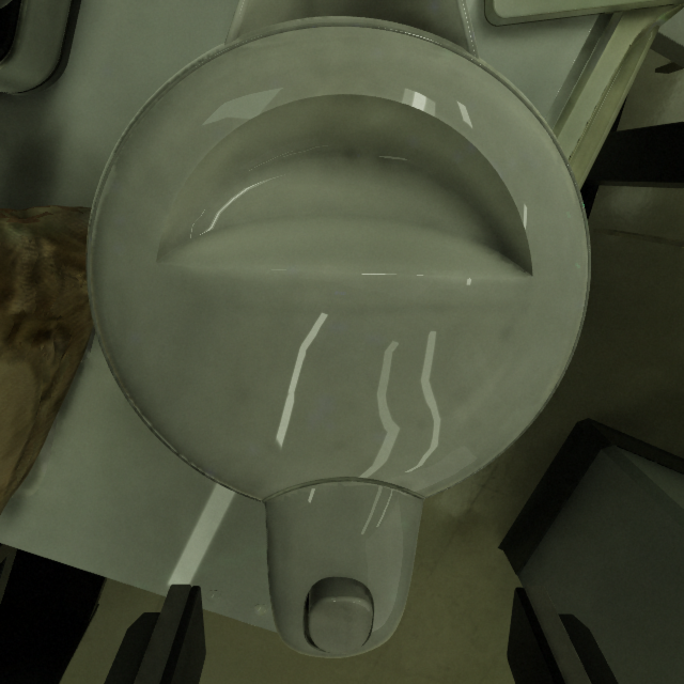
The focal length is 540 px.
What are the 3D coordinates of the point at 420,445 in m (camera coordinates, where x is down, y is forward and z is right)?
(0.021, 0.113, 0.016)

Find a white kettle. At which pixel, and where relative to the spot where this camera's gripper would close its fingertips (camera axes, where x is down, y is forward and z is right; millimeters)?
(348, 231), offset (-85, -27, -2)

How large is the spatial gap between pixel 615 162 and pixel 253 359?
954mm

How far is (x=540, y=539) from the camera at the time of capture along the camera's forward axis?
1.26 m

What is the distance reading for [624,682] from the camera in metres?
0.93

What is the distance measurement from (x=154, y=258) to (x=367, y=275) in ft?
0.13

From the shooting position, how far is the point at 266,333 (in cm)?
10.0

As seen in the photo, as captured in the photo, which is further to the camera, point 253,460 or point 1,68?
point 1,68

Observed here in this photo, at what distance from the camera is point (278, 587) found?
0.14 m

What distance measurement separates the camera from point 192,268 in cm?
10.0

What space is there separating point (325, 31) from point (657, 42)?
0.44 meters

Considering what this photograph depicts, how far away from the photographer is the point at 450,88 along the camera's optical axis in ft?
0.32

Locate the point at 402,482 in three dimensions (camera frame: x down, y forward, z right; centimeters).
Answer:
(3.0, 11.8, 1.3)

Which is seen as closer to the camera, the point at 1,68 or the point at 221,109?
the point at 221,109

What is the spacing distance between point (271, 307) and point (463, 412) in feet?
0.15

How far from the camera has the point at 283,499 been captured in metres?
0.12

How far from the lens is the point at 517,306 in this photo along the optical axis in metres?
0.11

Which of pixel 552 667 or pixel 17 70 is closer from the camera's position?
pixel 552 667
